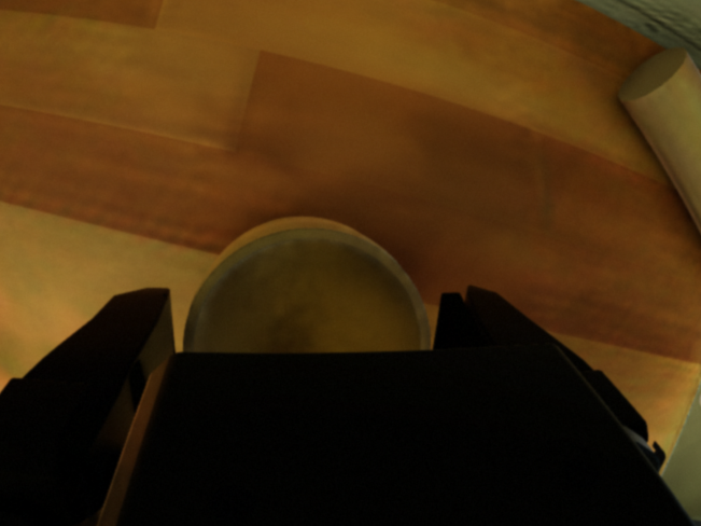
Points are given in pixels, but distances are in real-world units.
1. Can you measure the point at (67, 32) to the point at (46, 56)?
Looks like 0.9 cm.
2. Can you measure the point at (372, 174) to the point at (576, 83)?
Looks like 7.7 cm.
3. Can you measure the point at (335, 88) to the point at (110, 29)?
Looks like 6.9 cm.
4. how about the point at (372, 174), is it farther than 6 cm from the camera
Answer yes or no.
yes
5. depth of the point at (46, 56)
I'd estimate 12.4 cm.
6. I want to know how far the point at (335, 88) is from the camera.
13.9 cm or so.
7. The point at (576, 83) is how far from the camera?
The camera is 15.1 cm from the point at (576, 83).
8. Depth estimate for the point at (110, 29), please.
Roughly 12.6 cm.
